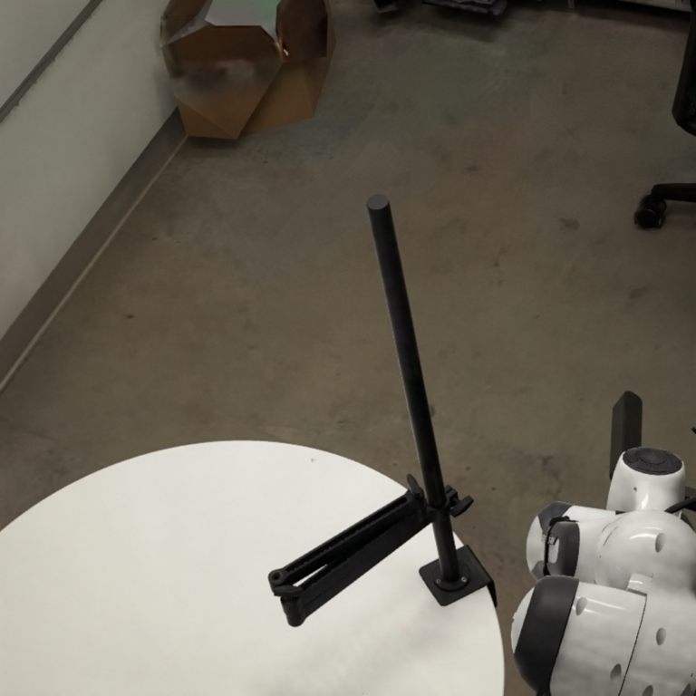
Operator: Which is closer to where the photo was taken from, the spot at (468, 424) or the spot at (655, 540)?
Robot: spot at (655, 540)
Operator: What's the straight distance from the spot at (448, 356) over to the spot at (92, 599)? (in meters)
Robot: 1.35
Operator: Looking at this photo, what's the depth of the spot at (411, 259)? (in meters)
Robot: 4.21
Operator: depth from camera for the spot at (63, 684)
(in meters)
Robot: 2.75
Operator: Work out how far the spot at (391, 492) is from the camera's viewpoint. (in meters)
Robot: 2.89
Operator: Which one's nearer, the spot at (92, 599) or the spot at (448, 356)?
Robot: spot at (92, 599)
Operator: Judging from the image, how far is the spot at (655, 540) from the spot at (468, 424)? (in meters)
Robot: 2.09
